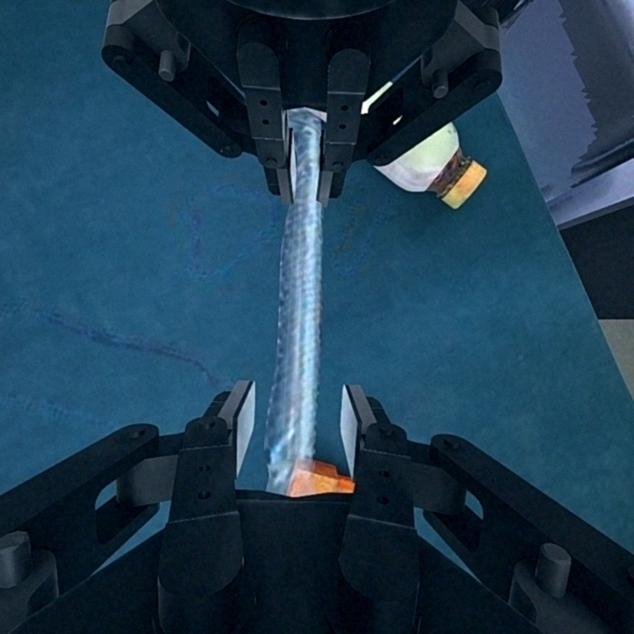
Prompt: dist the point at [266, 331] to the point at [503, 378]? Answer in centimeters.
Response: It's about 23.8 centimeters.

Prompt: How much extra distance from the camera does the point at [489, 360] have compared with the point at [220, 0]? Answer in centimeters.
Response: Estimated 26.0 centimeters.

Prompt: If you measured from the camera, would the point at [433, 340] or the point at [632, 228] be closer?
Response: Should be the point at [433, 340].

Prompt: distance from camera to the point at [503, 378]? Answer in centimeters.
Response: About 35.6 centimeters.

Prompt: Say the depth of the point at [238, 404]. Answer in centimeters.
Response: It's 12.6 centimeters away.

